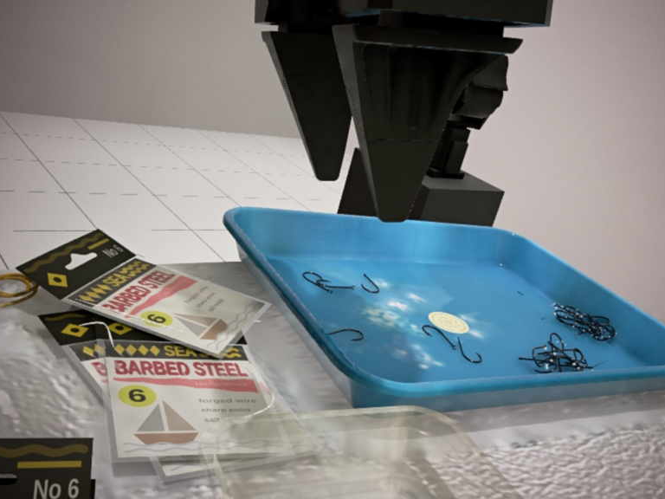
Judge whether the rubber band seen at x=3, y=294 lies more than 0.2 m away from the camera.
yes
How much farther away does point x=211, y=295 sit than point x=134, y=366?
0.070 m
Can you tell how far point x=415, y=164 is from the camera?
0.257 m
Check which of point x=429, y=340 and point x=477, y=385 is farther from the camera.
point x=429, y=340
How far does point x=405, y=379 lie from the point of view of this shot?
0.371 m
